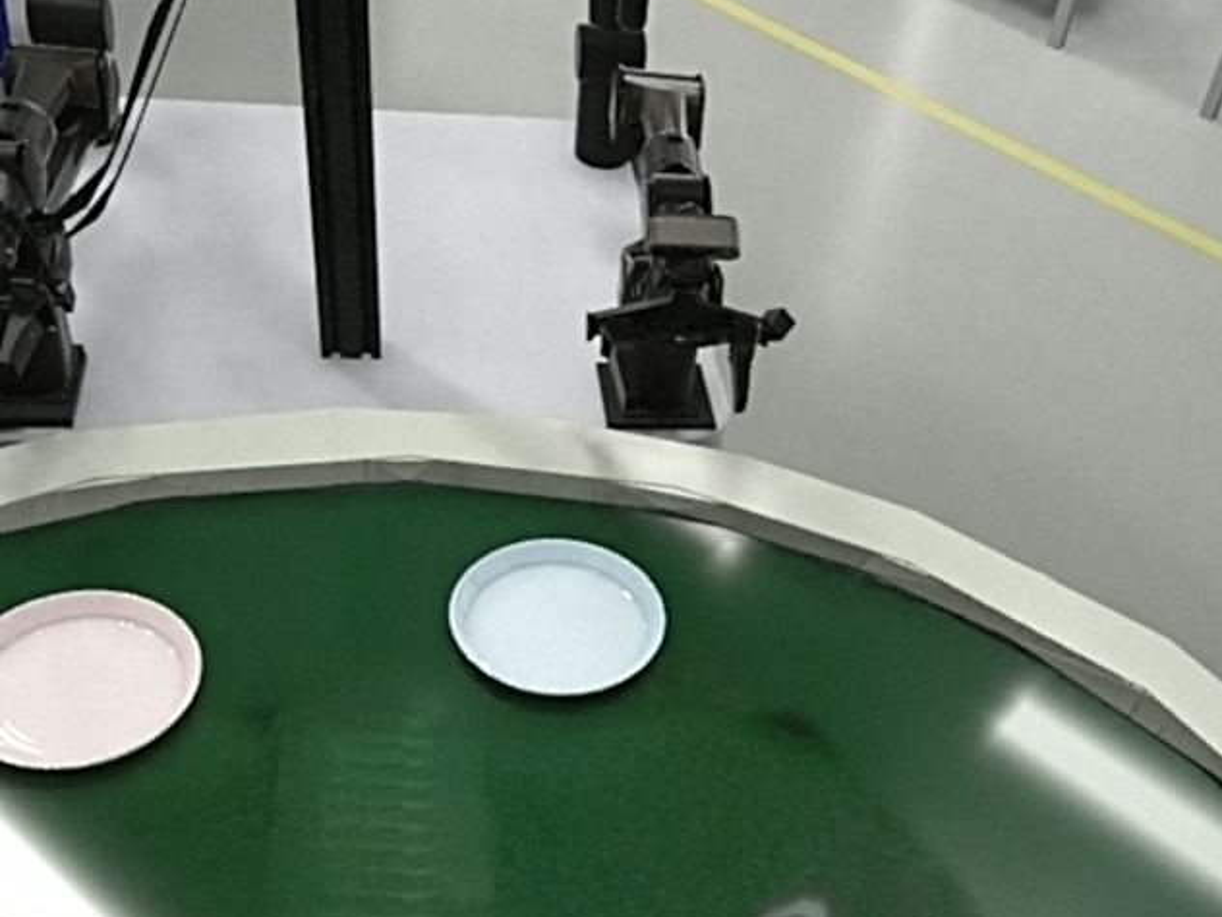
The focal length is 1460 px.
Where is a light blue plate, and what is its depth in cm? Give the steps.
Pixel: (552, 618)
Endpoints: (450, 618), (664, 618)
Apparent size = 664 - 450 = 214 px
True size ≈ 17.9 cm
Depth = focal length * true size / apparent size = 1460 * 17.9 / 214 = 122.1 cm
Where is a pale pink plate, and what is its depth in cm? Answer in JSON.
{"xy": [82, 703], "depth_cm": 112.0}
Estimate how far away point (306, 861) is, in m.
1.05
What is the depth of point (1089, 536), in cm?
271.2
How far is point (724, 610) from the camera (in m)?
1.29
